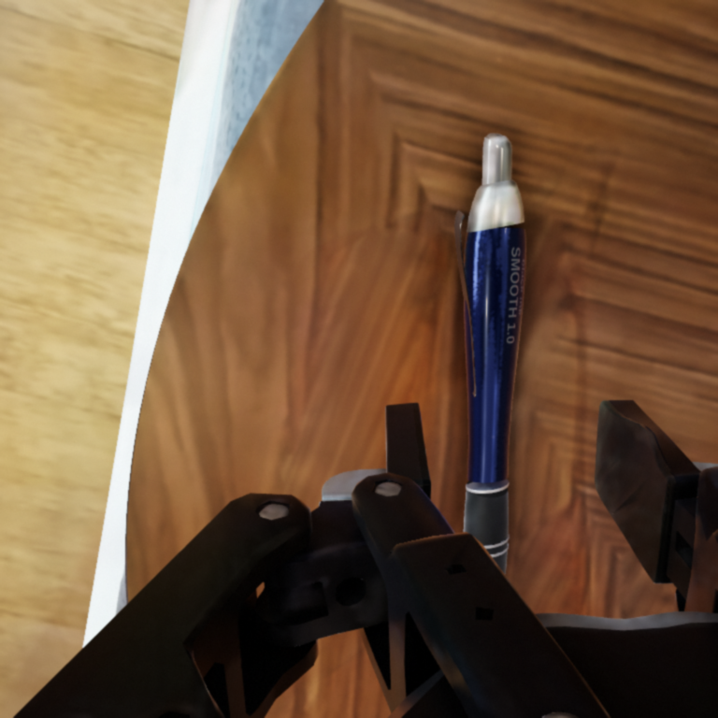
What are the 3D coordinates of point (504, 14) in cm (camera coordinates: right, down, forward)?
(3.3, -7.8, 17.5)

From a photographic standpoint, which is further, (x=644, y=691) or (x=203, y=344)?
(x=203, y=344)

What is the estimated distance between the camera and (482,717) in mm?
74

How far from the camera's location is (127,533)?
21.8cm

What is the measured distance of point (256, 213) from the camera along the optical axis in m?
0.19

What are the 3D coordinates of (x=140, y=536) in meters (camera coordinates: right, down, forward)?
(-0.062, 0.050, 0.218)

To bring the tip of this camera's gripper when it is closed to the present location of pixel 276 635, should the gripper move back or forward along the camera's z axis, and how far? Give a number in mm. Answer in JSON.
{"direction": "back", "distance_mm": 51}

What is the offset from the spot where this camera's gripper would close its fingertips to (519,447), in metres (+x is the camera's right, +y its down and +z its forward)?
(0.011, 0.006, 0.038)

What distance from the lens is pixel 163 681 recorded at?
0.08 m

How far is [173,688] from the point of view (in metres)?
0.08

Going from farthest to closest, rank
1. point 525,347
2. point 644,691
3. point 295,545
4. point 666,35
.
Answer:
point 525,347 → point 666,35 → point 295,545 → point 644,691

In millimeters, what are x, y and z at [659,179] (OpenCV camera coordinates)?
(73, -43, 186)

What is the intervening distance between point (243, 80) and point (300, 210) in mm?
513

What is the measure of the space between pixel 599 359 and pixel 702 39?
7.9cm

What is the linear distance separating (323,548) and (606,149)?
12.2 cm

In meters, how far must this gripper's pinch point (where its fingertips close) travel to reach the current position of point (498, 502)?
0.04

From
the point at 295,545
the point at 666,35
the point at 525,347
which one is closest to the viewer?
the point at 295,545

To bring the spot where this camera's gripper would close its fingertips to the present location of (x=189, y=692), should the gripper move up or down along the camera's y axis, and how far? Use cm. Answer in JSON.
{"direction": "down", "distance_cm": 1.7}

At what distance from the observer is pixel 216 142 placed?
70.1 centimetres

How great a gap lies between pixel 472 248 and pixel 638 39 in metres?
0.06

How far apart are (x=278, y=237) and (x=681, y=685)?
0.14 m

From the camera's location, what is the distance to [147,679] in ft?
0.28

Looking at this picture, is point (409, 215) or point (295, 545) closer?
point (295, 545)

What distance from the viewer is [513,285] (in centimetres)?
18.1

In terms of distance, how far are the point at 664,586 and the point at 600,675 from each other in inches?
5.90

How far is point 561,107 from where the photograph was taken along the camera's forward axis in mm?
181
